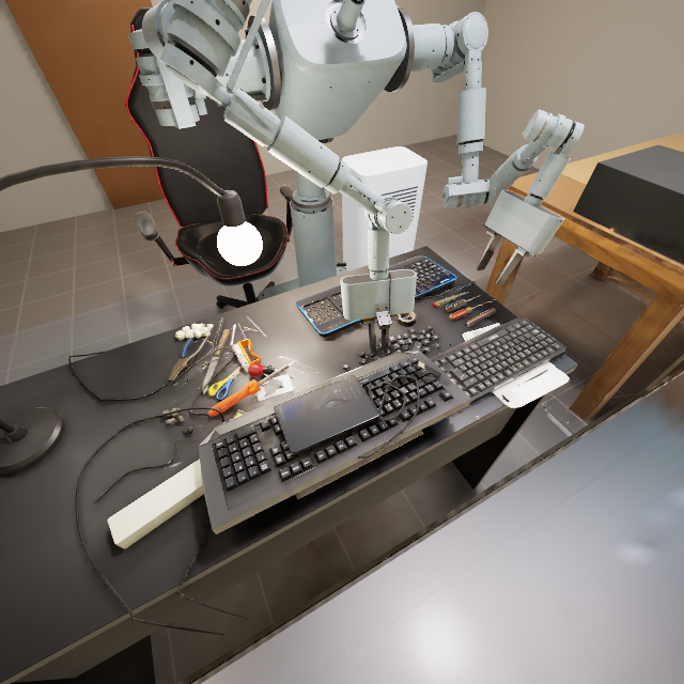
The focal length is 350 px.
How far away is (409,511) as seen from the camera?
134.8cm

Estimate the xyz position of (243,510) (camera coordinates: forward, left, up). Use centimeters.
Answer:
(52.5, 15.0, -25.5)

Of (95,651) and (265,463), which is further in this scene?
(95,651)

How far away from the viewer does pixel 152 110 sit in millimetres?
1452

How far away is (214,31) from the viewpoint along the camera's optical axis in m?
0.402

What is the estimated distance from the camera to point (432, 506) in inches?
53.56

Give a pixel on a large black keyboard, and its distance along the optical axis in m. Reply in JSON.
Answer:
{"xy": [231, 456], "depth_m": 0.579}

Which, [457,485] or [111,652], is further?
[457,485]

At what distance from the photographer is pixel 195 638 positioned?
110.2 centimetres

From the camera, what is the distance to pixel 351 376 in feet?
2.235

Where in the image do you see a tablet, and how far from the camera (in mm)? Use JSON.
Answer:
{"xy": [350, 410], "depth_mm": 624}

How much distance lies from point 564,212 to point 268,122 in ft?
4.017

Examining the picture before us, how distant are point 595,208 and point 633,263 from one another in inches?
8.76

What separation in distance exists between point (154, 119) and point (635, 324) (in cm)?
206.8

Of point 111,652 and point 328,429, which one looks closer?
point 328,429

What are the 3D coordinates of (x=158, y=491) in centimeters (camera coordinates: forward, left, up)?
(60.3, 32.0, -26.0)

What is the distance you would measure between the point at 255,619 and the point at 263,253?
4.658 ft

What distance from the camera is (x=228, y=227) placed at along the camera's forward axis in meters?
0.652

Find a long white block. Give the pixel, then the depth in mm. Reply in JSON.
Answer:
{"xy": [181, 490], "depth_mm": 604}

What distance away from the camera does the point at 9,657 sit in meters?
0.485

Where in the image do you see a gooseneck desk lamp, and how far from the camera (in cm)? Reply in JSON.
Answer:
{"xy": [234, 233], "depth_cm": 65.3}
